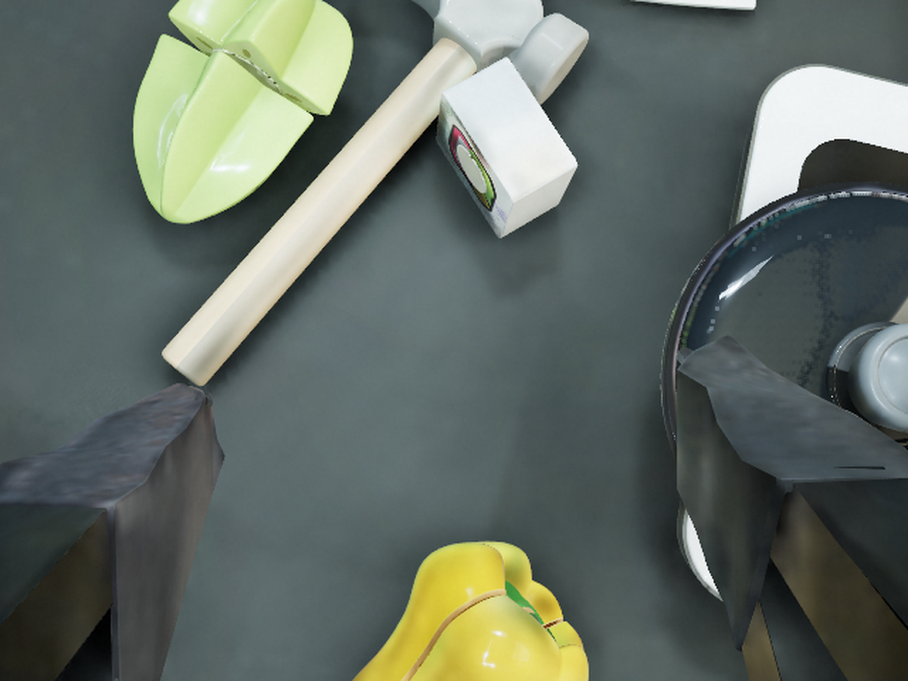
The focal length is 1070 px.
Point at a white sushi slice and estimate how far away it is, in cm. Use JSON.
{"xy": [485, 132], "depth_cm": 29.2}
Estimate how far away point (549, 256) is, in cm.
32.6
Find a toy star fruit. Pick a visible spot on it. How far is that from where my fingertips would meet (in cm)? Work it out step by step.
Where the fingertips would meet: pixel (438, 381), depth ~ 11.7 cm
Toy star fruit: pixel (231, 142), depth ~ 29.6 cm
Ahead = object depth - fingertip depth = 29.6 - 11.7 = 17.9 cm
Right of the fingertips ~ -6.0 cm
Down from the fingertips ~ -5.9 cm
Total distance = sqrt(ahead**2 + right**2 + down**2) = sqrt(17.9**2 + (-6.0)**2 + (-5.9)**2) = 19.8 cm
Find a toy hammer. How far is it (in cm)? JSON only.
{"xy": [241, 302], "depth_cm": 30.0}
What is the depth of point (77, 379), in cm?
31.0
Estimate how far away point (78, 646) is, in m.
0.087
